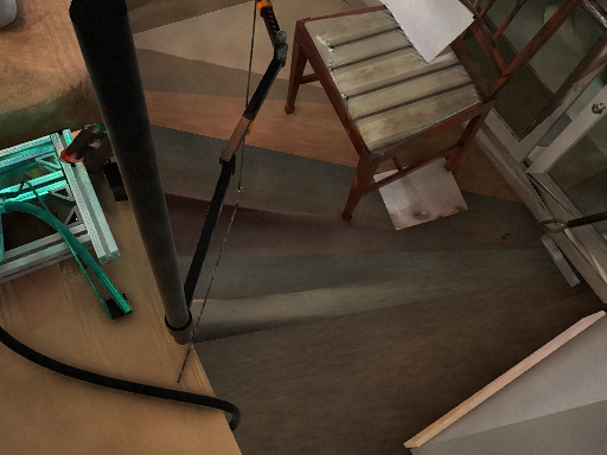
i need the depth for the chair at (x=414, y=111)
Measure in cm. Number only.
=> 172.6
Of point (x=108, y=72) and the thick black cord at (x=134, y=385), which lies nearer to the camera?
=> point (x=108, y=72)
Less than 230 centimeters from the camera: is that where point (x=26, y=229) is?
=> Yep
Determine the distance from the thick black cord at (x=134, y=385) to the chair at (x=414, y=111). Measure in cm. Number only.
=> 108.4
